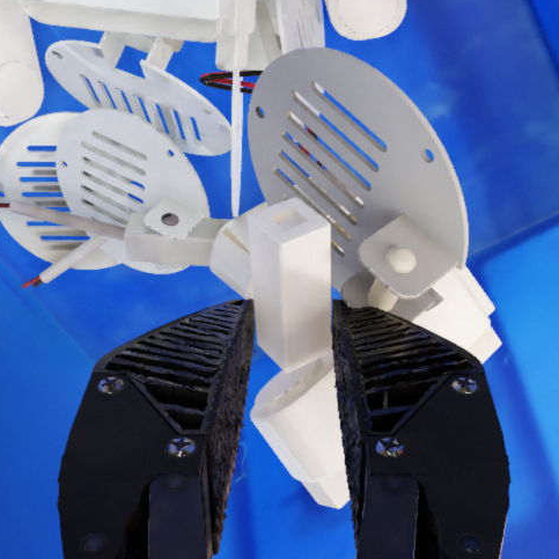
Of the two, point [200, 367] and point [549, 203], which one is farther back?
My answer is point [549, 203].
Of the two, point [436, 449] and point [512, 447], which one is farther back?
My answer is point [512, 447].
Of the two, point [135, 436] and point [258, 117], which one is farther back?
My answer is point [258, 117].
